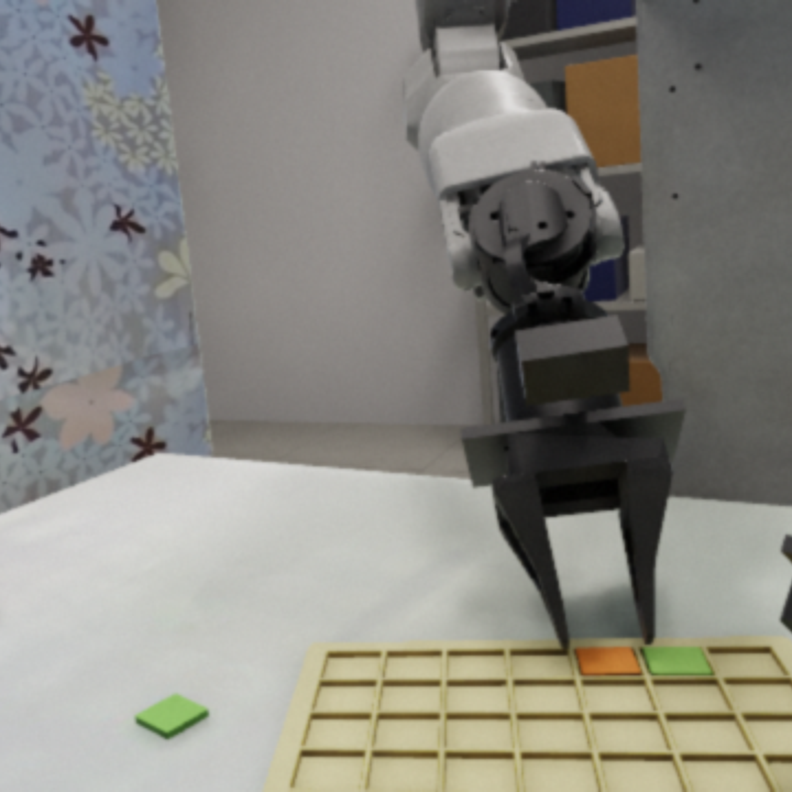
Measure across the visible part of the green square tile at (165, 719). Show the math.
Actual span ≈ 2.5 cm
Opposite edges: (147, 729), (195, 703)
Apparent span = √((195 - 147)² + (729 - 703)²) = 55 px
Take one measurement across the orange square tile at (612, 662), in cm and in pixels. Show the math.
Actual span ≈ 2.6 cm
Opposite edges: (576, 662), (635, 662)
Apparent span = 635 - 576 = 59 px
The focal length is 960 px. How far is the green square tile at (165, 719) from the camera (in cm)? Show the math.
Depth = focal length × actual span / apparent span = 960 × 2.5 / 55 = 43.6 cm
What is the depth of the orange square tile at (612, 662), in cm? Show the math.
Depth = focal length × actual span / apparent span = 960 × 2.6 / 59 = 42.3 cm
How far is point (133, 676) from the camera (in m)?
0.49
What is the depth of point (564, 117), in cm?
59.8
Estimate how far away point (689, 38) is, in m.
0.68
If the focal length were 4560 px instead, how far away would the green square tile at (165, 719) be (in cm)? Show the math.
Depth = focal length × actual span / apparent span = 4560 × 2.5 / 55 = 207.3 cm
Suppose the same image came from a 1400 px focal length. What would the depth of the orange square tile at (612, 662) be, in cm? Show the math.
Depth = focal length × actual span / apparent span = 1400 × 2.6 / 59 = 61.7 cm
